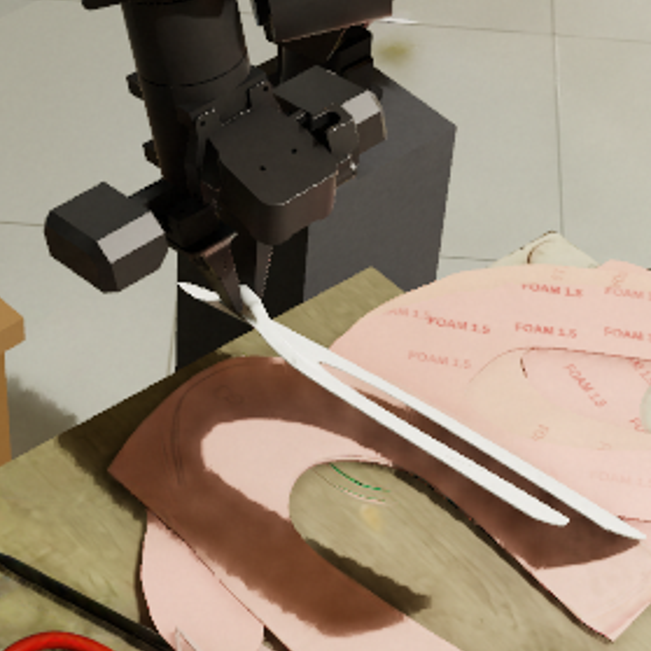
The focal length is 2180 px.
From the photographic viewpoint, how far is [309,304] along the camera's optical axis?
4.641 ft

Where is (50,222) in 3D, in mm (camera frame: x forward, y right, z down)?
(1112, -140, -52)

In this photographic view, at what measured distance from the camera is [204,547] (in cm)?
125.2

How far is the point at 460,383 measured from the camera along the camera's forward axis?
1.36 meters

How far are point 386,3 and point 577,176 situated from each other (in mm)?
1423

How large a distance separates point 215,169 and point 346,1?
4.12 inches

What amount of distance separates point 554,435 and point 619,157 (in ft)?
3.97

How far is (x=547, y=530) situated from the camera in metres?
1.28

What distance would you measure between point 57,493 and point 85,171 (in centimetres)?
118.3

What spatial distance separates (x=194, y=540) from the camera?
125.6cm

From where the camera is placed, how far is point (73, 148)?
2458mm

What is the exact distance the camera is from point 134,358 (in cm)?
222.5

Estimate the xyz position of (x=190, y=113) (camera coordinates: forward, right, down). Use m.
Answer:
(1.081, -0.067, -0.105)

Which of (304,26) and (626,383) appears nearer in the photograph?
(304,26)

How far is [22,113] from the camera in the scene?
249.7 centimetres
